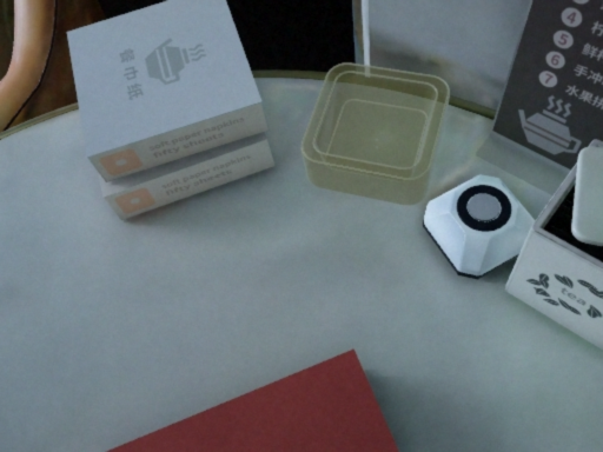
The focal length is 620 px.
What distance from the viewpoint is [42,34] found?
0.576 m

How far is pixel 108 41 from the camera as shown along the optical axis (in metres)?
0.446

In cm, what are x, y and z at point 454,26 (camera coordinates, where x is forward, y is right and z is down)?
(43.0, 10.5, -13.7)

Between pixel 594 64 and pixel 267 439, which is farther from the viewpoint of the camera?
pixel 594 64

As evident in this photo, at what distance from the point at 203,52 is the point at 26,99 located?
0.763 ft

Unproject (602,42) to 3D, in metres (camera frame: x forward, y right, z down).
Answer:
(0.338, 0.163, -0.099)

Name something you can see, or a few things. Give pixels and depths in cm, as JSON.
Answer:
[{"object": "translucent yellow container", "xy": [364, 144], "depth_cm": 44.6}, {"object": "white box", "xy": [200, 66], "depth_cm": 42.4}, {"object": "white call button", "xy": [468, 239], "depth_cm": 38.2}]

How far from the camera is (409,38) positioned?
46.6 cm

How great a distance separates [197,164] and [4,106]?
9.87 inches

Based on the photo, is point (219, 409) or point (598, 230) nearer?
point (598, 230)

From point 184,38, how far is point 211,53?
27 millimetres

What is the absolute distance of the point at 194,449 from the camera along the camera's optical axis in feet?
1.083

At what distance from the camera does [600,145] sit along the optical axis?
33.5cm

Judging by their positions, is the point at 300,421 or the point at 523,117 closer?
the point at 300,421

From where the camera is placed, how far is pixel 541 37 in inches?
14.19

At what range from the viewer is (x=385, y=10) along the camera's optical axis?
45.7cm

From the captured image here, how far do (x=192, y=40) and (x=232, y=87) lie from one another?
0.055 m

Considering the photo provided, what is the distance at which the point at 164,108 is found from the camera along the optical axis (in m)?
0.411
